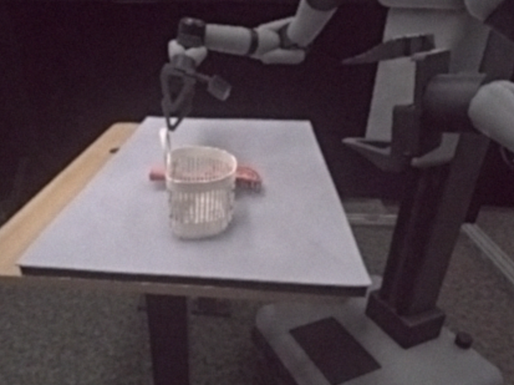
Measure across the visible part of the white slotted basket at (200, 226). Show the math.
Real size ≈ 10.6 cm
Edge pixels: (166, 184), (235, 176)
Apparent size = √((235 - 166)² + (184 - 176)²) = 69 px
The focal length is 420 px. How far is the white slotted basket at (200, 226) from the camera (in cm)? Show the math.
Depth = focal length · real size / apparent size = 420 · 10.6 / 69 = 64.5 cm
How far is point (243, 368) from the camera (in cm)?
128.5
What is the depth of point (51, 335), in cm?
140.5
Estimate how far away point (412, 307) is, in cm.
105.6
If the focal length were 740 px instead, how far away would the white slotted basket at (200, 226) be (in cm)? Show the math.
Depth = focal length · real size / apparent size = 740 · 10.6 / 69 = 113.7 cm
